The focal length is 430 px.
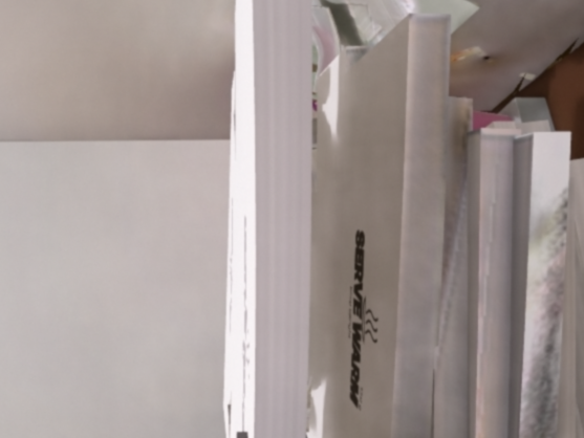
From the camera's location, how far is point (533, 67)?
1.739 feet

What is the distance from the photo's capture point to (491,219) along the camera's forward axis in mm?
148

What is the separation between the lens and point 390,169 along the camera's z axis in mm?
159

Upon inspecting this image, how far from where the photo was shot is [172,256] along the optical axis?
1.949ft

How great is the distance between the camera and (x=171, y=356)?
54.5 cm

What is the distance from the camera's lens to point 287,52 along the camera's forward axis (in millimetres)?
88

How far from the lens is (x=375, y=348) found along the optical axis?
168 millimetres

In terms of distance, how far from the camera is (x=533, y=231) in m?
0.141

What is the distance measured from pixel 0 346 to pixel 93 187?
0.255 m

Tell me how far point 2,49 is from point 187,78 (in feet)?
0.707

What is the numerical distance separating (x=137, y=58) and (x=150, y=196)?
20.4 centimetres

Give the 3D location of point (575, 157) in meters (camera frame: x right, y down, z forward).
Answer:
(0.269, -0.058, 0.491)

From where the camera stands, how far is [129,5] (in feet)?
1.399

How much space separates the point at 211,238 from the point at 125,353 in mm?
197

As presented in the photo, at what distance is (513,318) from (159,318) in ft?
1.617

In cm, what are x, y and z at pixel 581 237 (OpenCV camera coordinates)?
(11.5, 0.8, 20.5)

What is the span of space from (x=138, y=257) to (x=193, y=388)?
0.193 meters

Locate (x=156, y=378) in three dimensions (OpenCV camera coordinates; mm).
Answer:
(-178, 208, 531)
